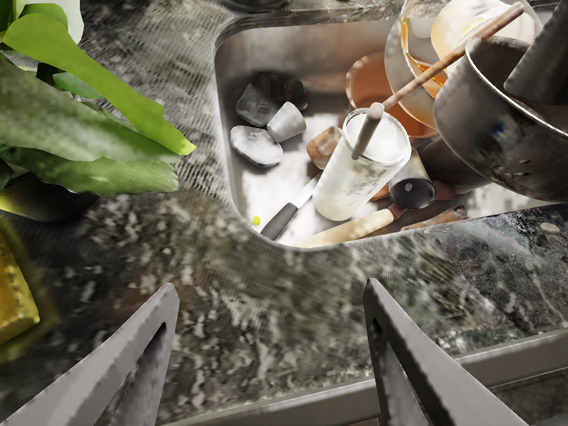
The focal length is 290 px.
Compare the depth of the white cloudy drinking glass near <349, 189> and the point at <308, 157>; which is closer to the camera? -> The white cloudy drinking glass near <349, 189> is the nearer one.
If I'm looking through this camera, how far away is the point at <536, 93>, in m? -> The point at <536, 93> sits about 0.185 m away.
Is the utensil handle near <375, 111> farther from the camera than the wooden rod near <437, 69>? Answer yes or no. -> no
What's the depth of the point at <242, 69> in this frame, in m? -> Somewhere near 0.435 m.
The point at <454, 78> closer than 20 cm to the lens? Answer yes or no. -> no
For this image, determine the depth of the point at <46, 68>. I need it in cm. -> It's 19.3 cm away.
